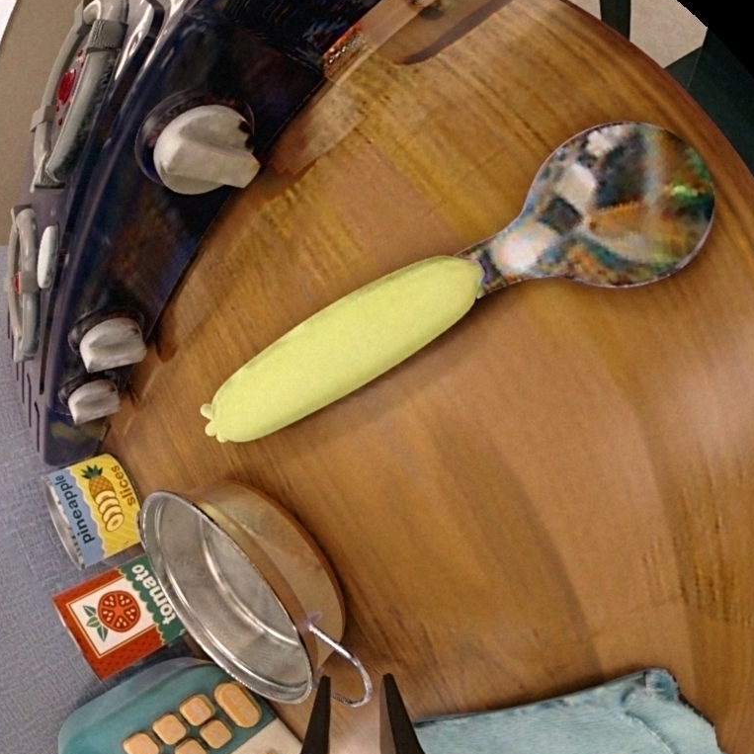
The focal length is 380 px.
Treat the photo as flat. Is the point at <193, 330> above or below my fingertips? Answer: above
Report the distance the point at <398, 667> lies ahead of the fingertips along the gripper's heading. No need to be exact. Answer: 0.02m
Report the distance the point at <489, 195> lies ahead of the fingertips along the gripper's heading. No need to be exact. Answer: 0.01m
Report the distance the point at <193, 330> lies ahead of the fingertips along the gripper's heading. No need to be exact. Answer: 0.08m
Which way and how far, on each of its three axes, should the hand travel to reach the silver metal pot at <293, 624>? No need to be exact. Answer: left by 0.02m; up by 0.02m; forward by 0.01m
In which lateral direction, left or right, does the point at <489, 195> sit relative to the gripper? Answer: right
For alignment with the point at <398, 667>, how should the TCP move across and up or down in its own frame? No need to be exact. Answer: right by 0.02m; down by 0.02m
